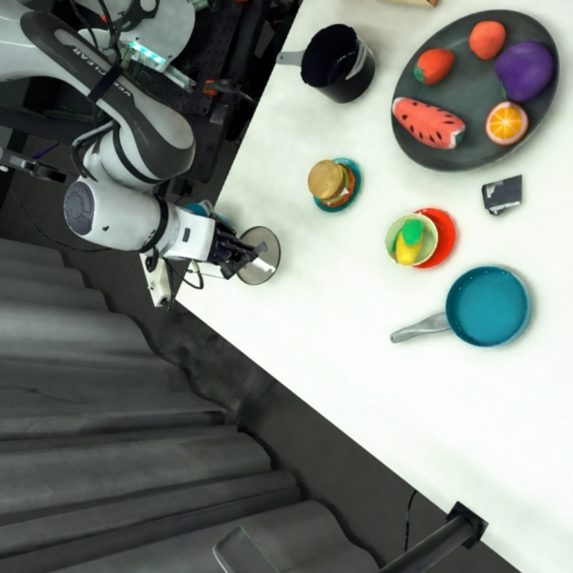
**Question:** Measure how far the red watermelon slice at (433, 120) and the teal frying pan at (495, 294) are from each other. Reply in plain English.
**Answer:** The distance from the red watermelon slice at (433, 120) to the teal frying pan at (495, 294) is 27.3 cm.

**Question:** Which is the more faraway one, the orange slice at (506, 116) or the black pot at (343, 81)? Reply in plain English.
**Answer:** In this photo, of the orange slice at (506, 116) and the black pot at (343, 81), the more distant one is the black pot.

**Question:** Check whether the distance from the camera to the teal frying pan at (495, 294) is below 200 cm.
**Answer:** Yep

